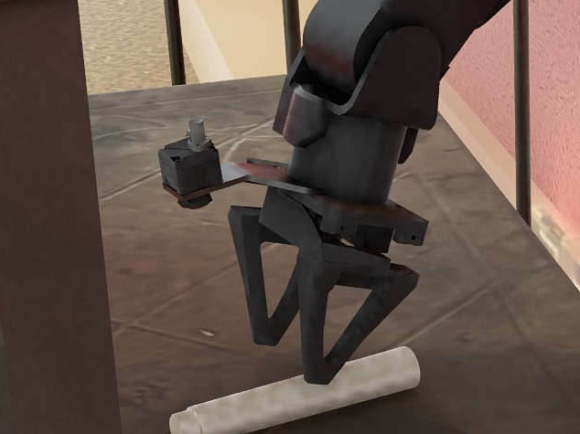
1. whats closer to the camera the white cylinder @ (296, 406) or pixel (38, 120)
pixel (38, 120)
2. I need to know which of pixel (17, 270) and pixel (288, 381) is farther from the camera.
pixel (288, 381)
3. distance from camera to pixel (420, 79), in metres? Round it. Just the number.
1.07
4. Pixel (59, 90) or pixel (515, 93), farther from camera?
pixel (515, 93)
5. Depth to pixel (72, 83), please. Answer in metres. Round it. Just the number.
0.69
6. Straight-line distance, the white cylinder @ (296, 406) to pixel (38, 120), in metres? Round it. Just the number.
0.46
